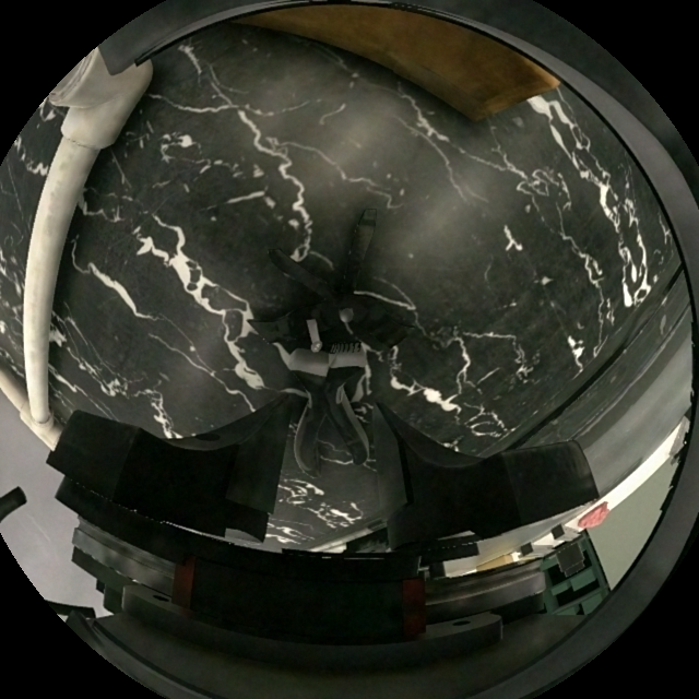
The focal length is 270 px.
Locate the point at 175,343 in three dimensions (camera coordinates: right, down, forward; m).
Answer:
(-0.103, -0.004, 0.138)

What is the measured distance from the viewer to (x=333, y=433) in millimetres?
177

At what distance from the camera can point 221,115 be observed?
79 mm

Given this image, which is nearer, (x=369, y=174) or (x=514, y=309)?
(x=369, y=174)

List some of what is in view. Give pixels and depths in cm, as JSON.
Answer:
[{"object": "pliers", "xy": [345, 360], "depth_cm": 12.9}]

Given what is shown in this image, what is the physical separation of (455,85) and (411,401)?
0.166 meters

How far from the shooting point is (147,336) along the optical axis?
0.444 ft

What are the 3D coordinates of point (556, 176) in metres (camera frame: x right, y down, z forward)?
(0.107, -0.090, 0.091)

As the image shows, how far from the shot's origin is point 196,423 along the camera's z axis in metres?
0.173

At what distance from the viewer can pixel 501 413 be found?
175mm

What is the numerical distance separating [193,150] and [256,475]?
141 mm

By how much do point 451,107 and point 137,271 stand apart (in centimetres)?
17.7

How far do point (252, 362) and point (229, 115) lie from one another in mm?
128

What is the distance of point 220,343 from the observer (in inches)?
5.48

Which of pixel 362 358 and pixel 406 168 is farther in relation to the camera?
pixel 362 358

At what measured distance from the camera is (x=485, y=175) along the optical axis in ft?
0.316

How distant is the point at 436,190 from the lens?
102 mm

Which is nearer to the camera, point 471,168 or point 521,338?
point 471,168
